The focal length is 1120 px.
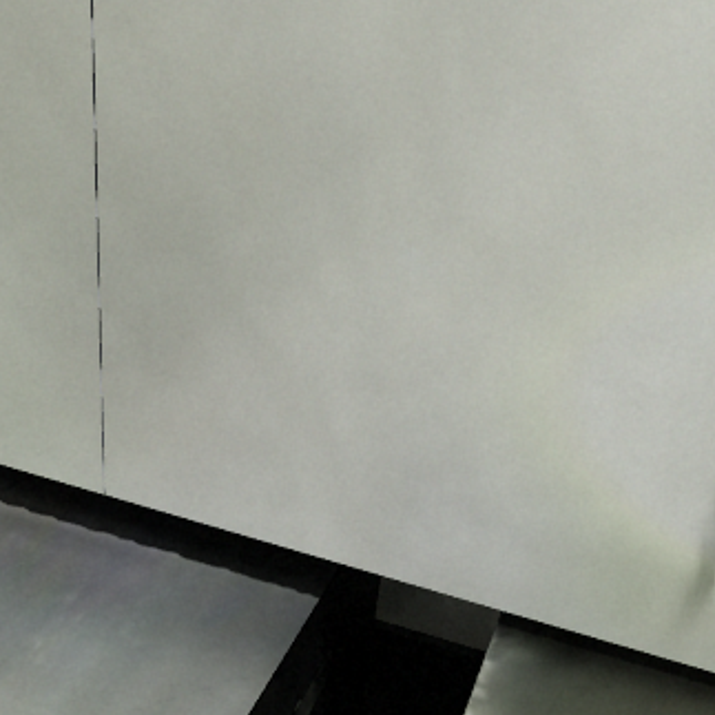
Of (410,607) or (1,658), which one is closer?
(1,658)

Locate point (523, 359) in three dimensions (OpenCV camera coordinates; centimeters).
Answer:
(10.1, 0.1, 67.8)

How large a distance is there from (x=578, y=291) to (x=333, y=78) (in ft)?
0.611

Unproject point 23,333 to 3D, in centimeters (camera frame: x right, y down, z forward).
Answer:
(-23.4, -1.7, 79.7)

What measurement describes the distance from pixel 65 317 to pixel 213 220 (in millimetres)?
145

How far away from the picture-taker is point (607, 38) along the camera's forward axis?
58.1 cm

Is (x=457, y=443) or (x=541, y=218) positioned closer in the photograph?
(x=541, y=218)

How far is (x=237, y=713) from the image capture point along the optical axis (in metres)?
0.726

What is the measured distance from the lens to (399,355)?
0.705 metres

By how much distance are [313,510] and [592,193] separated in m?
0.303

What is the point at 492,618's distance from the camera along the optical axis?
121.3 centimetres

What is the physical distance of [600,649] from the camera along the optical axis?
0.763 meters

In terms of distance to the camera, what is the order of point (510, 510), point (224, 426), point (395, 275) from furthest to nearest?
point (224, 426), point (510, 510), point (395, 275)

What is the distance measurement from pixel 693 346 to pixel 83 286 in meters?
0.400

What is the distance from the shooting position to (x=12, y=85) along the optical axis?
0.712 metres

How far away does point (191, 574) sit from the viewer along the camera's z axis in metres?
0.840

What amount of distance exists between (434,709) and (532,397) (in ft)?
2.284

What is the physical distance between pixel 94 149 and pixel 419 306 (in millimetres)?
228

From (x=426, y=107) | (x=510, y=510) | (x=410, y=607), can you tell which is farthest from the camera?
(x=410, y=607)

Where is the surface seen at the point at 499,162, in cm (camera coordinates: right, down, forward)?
(8.0, -11.0, 62.9)

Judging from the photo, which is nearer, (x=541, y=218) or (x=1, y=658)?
(x=541, y=218)

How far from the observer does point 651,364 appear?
2.137ft

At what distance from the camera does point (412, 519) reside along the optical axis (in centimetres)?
75.7
